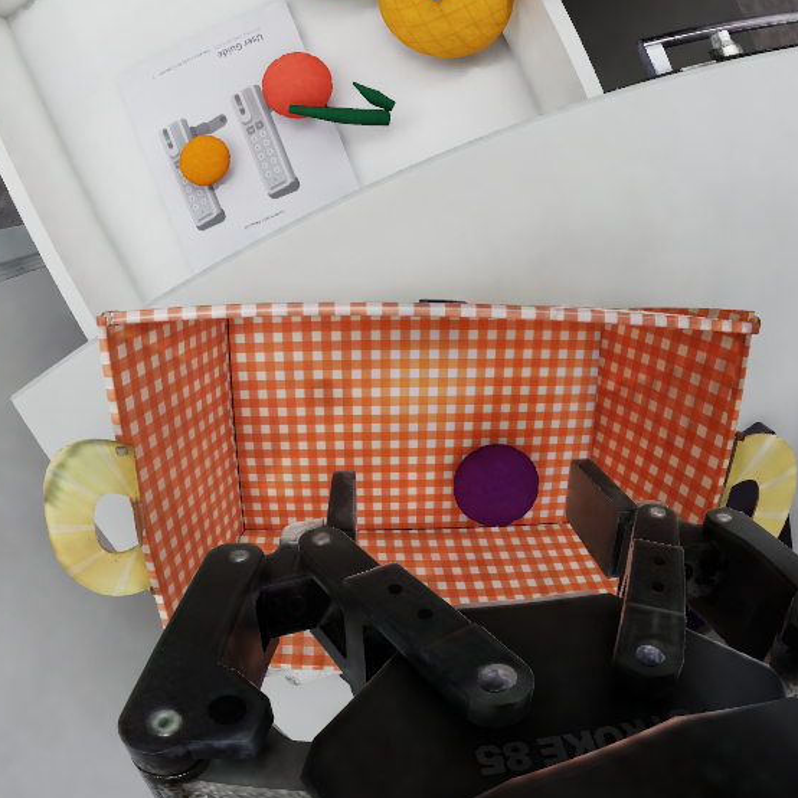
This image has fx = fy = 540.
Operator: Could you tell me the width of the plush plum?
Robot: 47 mm or so.
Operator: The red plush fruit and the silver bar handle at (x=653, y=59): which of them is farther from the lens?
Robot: The silver bar handle, I'd say.
